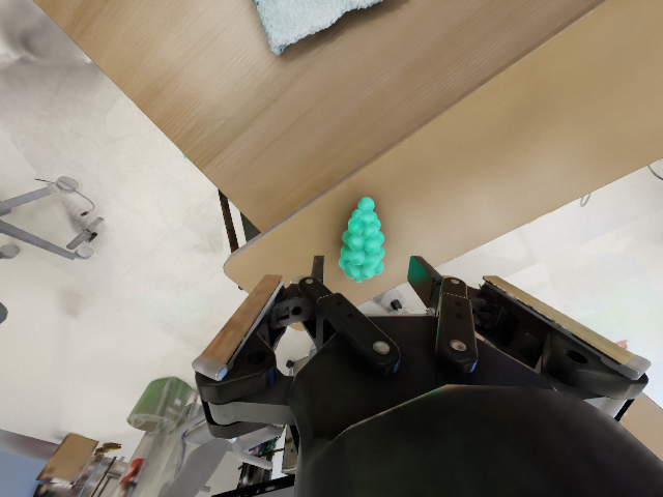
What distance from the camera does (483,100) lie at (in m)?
0.170

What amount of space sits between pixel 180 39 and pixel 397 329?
1.179 feet

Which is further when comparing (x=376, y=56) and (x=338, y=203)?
(x=376, y=56)

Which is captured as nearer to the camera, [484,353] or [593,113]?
[484,353]

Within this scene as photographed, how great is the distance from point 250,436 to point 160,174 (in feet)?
5.072

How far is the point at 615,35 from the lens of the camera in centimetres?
15.2

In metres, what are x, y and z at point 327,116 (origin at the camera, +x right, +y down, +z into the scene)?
(-0.005, -0.170, 0.285)

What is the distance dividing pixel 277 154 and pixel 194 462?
5.165 ft

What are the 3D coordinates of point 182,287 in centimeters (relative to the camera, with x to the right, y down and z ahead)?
(-89.6, 23.4, 133.3)

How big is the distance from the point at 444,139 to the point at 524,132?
0.066 meters

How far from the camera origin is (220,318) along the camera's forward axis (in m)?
1.483

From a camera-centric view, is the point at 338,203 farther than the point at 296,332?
No

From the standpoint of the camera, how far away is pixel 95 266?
1236mm

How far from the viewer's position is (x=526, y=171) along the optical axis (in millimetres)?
201

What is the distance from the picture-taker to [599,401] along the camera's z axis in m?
0.071

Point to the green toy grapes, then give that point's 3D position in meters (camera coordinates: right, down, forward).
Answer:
[361,265], at (0.028, 0.016, 0.206)

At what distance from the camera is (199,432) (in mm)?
1270

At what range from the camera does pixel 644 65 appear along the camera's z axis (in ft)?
0.530
